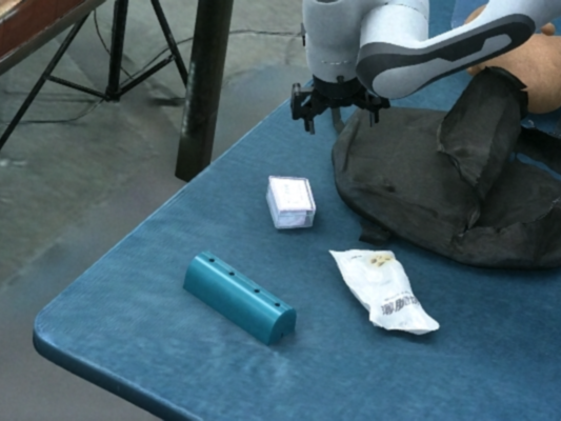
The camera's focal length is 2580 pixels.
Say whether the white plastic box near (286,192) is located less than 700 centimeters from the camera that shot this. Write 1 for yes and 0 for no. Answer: 1
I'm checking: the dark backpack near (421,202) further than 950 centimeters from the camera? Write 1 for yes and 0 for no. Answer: 0
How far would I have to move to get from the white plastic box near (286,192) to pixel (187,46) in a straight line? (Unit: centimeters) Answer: 187 centimeters
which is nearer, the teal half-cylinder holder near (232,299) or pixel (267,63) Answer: The teal half-cylinder holder near (232,299)
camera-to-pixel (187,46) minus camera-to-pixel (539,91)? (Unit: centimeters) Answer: 157 centimeters
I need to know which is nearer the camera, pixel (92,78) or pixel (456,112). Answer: Pixel (456,112)
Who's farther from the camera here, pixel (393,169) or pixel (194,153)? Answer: Pixel (194,153)
